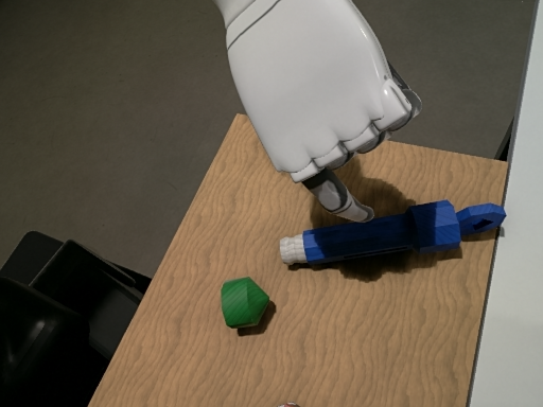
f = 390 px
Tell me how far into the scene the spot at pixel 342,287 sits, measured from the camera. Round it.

32 centimeters

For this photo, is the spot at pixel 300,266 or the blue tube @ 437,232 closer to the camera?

the blue tube @ 437,232

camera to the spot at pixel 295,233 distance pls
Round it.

35 centimeters

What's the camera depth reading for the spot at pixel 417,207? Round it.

31 centimeters

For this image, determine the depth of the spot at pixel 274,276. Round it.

34 centimeters

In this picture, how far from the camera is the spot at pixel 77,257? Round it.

60 centimeters

